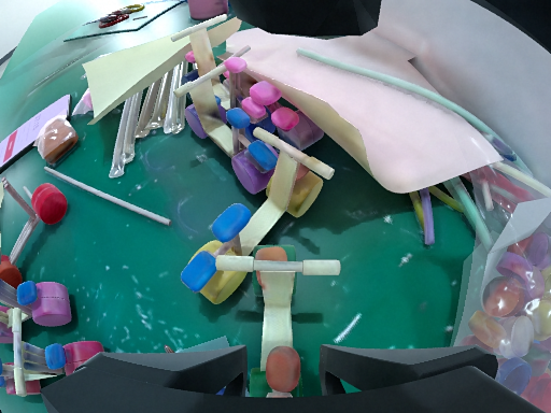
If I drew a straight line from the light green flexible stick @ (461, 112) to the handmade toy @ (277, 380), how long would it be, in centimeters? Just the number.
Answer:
25.5
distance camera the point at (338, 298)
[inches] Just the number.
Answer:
6.5
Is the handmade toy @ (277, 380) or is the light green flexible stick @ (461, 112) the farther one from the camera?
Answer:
light green flexible stick
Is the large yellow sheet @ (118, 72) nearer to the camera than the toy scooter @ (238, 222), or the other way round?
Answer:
toy scooter
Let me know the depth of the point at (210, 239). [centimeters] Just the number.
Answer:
18.5
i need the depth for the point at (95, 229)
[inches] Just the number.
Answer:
7.4
